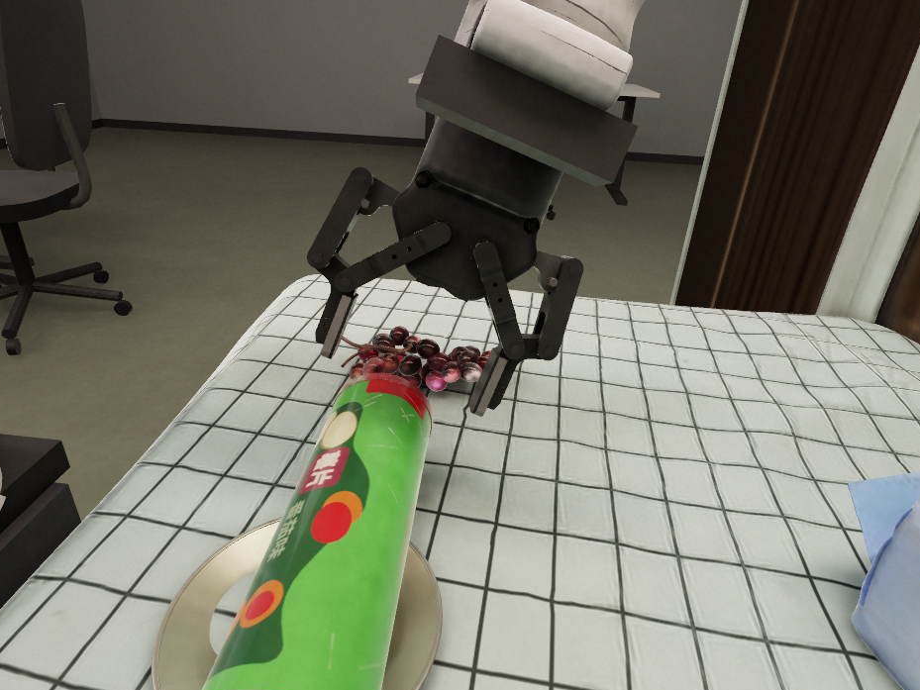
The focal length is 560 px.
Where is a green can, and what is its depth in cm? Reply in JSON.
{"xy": [324, 568], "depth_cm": 23.3}
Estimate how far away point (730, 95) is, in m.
1.43
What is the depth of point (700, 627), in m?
0.30
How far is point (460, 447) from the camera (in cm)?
42.5
